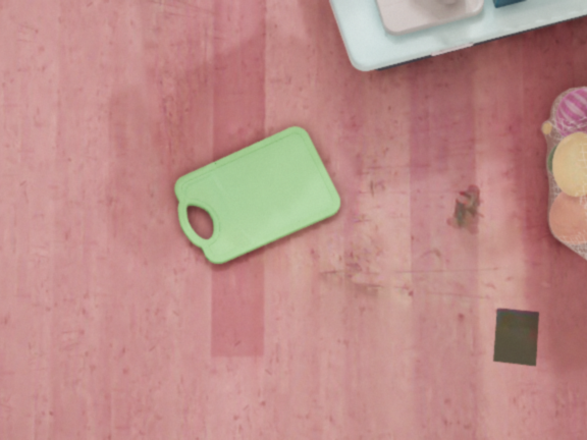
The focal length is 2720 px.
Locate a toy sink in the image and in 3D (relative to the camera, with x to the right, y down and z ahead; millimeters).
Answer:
(367, 24), at (65, -171, 2386)

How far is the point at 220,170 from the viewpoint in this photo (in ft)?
8.026

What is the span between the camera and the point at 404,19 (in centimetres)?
237.8

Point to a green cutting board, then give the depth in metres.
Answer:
[294, 186], 2.444 metres

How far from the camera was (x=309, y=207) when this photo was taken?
8.001ft

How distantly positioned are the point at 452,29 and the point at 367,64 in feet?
0.271

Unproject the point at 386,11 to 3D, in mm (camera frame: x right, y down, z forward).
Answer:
(82, -182, 2379)

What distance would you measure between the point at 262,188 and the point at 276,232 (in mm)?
43

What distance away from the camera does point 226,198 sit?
2.439 metres

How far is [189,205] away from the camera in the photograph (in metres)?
2.439

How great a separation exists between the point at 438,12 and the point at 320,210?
8.24 inches

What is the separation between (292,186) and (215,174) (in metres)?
0.070

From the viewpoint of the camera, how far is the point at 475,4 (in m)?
2.383

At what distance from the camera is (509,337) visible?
7.922 ft

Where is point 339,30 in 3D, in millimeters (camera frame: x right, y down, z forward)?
(41, -167, 2393)

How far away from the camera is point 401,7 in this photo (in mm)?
2381
